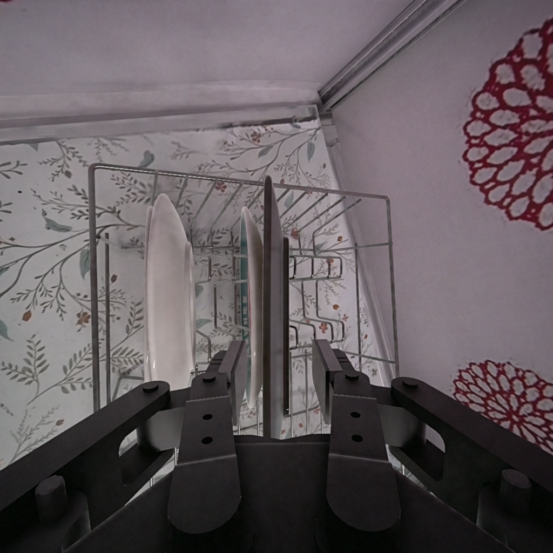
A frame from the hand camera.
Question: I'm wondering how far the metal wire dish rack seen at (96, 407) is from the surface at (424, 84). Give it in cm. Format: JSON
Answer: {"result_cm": 50.7}

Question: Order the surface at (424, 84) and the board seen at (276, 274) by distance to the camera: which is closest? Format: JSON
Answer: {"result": "board seen at (276, 274)"}

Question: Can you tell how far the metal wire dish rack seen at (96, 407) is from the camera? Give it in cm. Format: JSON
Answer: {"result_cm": 23.3}

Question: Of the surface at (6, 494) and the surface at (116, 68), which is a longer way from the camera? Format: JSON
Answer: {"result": "surface at (116, 68)"}

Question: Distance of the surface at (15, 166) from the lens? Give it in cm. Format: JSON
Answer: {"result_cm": 30.4}

